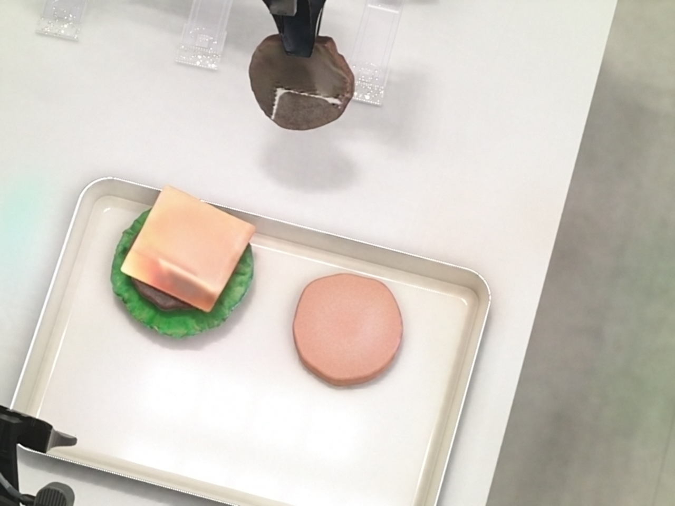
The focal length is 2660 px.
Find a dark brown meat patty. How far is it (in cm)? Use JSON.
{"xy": [284, 78], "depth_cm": 220.0}
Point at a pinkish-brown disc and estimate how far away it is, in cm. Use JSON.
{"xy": [367, 333], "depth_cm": 223.6}
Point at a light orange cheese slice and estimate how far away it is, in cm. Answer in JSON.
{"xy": [184, 255], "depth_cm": 223.4}
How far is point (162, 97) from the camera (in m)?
2.331
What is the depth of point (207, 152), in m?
2.313
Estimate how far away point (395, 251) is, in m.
2.254
